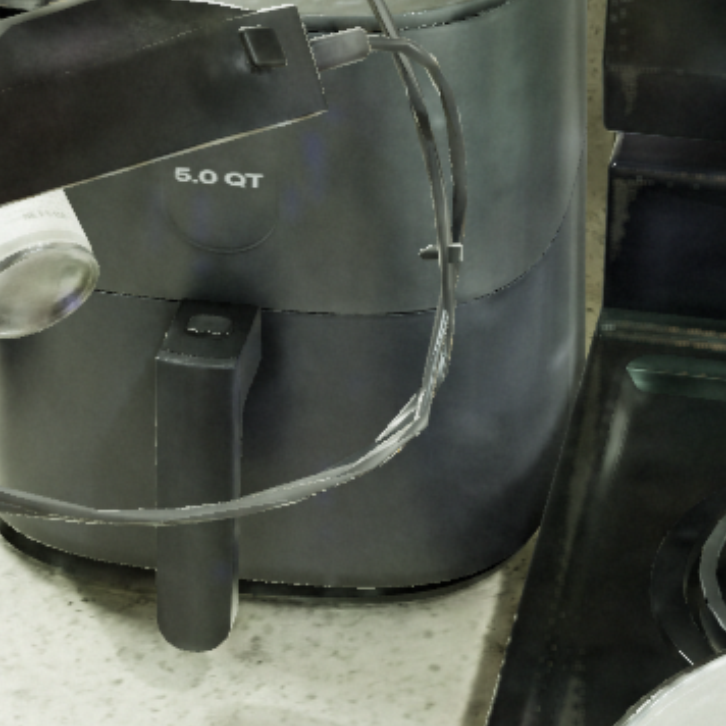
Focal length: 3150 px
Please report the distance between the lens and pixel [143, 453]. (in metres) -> Roughly 1.35 meters from the viewpoint.
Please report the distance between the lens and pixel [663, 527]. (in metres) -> Roughly 1.35 meters from the viewpoint.
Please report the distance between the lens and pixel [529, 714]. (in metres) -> Roughly 1.23 meters from the viewpoint.
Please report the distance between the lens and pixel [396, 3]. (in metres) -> Roughly 1.24 meters from the viewpoint.
